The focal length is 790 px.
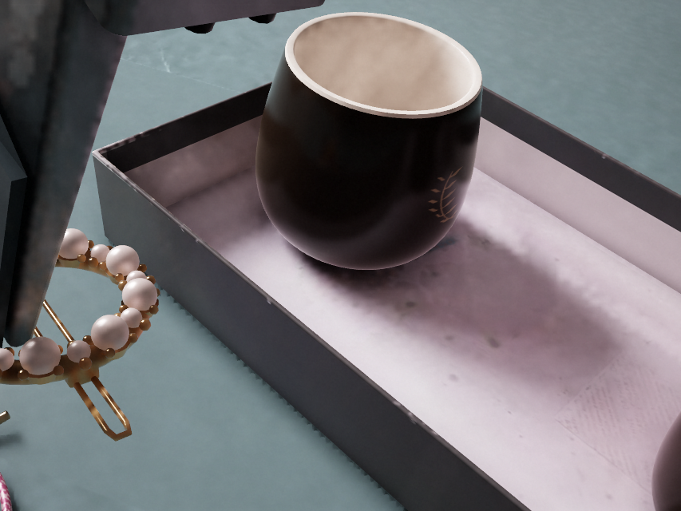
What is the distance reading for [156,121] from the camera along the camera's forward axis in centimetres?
37.3

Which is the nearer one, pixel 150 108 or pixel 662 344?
pixel 662 344

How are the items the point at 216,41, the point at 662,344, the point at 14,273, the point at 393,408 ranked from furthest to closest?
the point at 216,41 → the point at 662,344 → the point at 393,408 → the point at 14,273

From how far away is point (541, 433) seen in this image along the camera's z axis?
0.270m

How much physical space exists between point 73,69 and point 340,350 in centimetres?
21.0

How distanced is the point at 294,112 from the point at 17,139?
18.0 centimetres

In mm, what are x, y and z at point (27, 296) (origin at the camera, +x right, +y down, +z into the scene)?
(-46, 6, 116)

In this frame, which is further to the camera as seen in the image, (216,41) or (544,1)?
(544,1)

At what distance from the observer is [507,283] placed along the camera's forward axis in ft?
1.060

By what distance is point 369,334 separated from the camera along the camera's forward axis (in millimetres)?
291

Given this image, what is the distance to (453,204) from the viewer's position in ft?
0.961

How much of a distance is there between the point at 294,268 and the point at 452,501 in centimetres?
11.9

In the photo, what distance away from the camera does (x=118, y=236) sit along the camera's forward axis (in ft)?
0.988

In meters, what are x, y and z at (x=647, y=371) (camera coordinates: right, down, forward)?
(0.115, 0.044, 0.299)

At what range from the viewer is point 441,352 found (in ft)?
0.953

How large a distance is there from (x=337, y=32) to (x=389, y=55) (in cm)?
2.6

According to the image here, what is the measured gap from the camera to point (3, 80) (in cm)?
9.3

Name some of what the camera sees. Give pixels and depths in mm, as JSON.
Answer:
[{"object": "oval pearl hair clip", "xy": [113, 334], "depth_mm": 123}, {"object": "short round black mug", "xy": [355, 106], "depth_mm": 258}]
